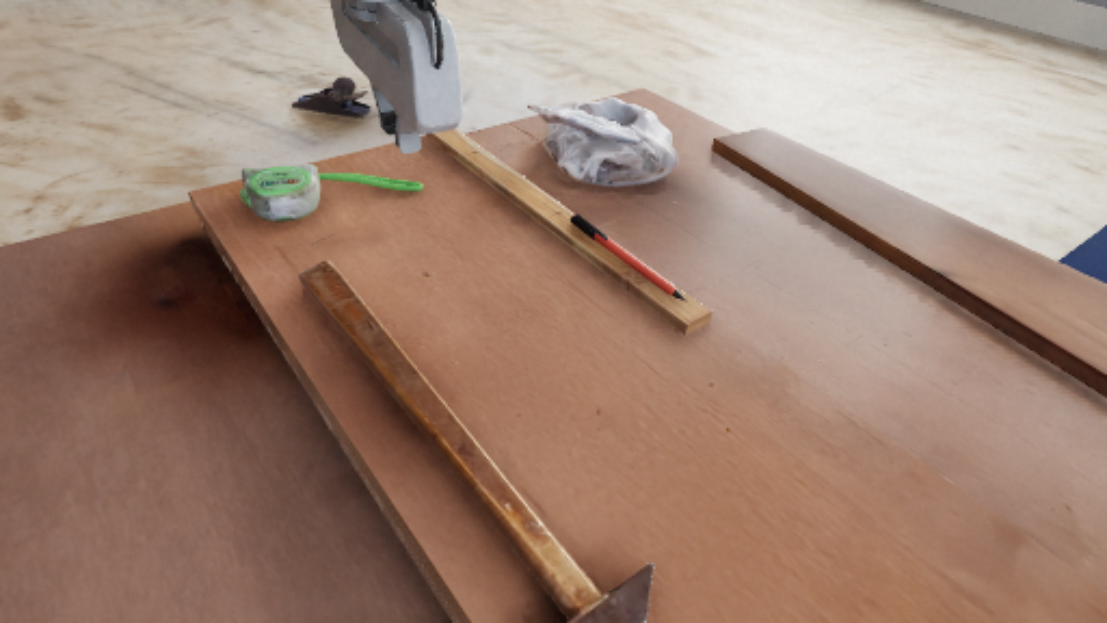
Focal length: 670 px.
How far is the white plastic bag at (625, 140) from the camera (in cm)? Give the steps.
Physical size ≈ 16.0 cm
Edges: (547, 149), (671, 136)
Apparent size = sqrt((671 - 547)^2 + (149 - 136)^2) = 125 px
Depth = focal length * physical size / apparent size = 670 * 16.0 / 125 = 85.8 cm
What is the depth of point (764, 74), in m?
1.421
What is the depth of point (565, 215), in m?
0.643
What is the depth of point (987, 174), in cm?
110.1
